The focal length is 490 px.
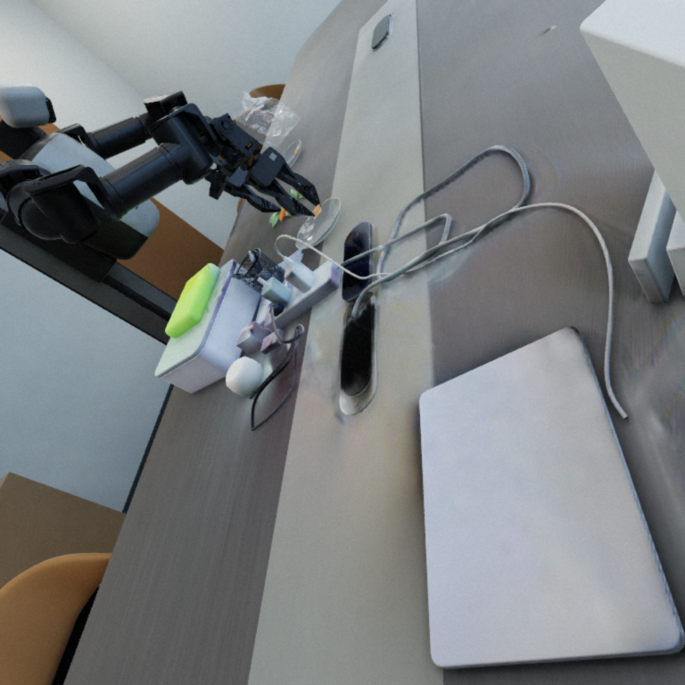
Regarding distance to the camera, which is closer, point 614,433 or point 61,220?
point 614,433

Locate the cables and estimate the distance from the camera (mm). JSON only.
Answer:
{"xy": [524, 173], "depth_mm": 736}

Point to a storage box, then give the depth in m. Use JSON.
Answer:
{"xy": [177, 348], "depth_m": 1.208}

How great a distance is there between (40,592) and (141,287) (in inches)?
36.48

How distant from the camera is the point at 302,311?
1053 millimetres

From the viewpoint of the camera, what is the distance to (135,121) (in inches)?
60.99

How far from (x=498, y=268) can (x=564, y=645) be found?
458mm

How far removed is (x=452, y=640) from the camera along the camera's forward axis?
0.448 metres

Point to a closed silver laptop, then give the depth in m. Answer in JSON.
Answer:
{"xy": [541, 434], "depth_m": 0.492}

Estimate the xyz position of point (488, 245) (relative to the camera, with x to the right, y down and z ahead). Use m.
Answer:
(0.216, -0.143, 0.731)

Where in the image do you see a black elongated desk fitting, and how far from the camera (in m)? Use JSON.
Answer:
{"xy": [359, 399], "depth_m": 0.754}

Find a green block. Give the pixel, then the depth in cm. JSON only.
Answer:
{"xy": [201, 284], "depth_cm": 122.8}

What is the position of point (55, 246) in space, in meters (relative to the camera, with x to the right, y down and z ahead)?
(-0.783, -0.262, 1.347)

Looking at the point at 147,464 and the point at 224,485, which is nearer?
the point at 224,485

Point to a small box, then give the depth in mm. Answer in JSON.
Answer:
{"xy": [255, 338], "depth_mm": 1097}

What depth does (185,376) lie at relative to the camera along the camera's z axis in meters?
1.202

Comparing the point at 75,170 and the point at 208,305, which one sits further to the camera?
the point at 208,305

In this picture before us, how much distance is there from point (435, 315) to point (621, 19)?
0.580m

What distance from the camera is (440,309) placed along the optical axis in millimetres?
734

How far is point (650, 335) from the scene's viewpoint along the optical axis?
48.0 centimetres

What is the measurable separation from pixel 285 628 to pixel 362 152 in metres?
1.118

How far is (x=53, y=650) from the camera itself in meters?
1.377

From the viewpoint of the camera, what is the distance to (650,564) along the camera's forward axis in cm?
37.2
